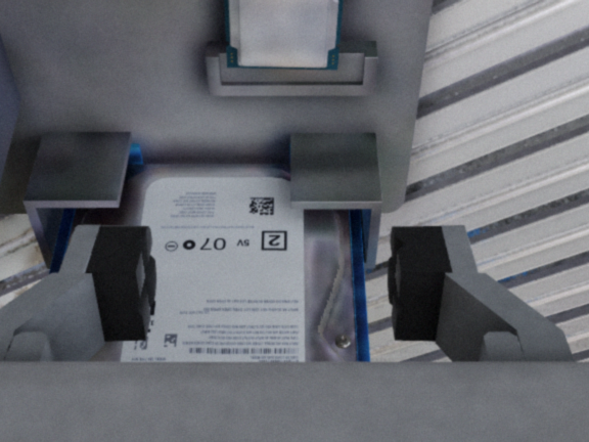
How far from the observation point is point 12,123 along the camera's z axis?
28.8cm

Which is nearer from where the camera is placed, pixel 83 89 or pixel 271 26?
pixel 271 26

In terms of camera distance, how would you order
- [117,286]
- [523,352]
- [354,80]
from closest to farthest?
[523,352], [117,286], [354,80]

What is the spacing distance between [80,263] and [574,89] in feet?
0.716

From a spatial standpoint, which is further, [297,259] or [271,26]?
[297,259]

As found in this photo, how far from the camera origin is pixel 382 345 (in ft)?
1.426

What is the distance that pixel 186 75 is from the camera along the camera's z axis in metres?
0.291

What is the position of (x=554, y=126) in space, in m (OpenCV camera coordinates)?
(0.101, -0.037, 0.320)

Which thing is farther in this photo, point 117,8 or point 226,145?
point 226,145

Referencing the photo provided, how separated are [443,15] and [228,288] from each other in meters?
0.118

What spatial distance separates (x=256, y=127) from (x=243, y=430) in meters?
0.208

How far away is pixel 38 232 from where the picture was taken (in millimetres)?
300

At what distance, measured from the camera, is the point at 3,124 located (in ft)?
0.910

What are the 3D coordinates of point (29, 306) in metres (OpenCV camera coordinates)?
(-0.046, 0.015, 0.144)

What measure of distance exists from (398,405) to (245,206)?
0.629 feet

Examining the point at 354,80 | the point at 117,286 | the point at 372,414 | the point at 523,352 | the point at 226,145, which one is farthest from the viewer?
the point at 226,145

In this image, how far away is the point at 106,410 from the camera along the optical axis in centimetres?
11.4

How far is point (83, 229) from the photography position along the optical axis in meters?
0.163

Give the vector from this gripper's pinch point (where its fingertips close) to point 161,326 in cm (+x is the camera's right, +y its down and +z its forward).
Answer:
(-3.9, 2.9, 9.5)

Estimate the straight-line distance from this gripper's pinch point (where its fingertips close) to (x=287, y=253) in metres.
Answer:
0.114

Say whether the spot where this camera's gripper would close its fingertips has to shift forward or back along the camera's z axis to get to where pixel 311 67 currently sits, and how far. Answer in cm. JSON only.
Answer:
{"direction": "forward", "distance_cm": 10.2}

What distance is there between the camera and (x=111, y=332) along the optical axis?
0.162 metres

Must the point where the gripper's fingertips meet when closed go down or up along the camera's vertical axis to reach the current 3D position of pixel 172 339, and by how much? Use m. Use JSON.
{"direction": "down", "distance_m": 0.033}

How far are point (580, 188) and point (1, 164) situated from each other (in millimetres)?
229

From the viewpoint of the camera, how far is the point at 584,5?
279mm

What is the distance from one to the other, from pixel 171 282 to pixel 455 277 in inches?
5.79

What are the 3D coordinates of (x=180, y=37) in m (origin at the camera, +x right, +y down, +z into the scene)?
(-0.039, -0.062, 0.279)
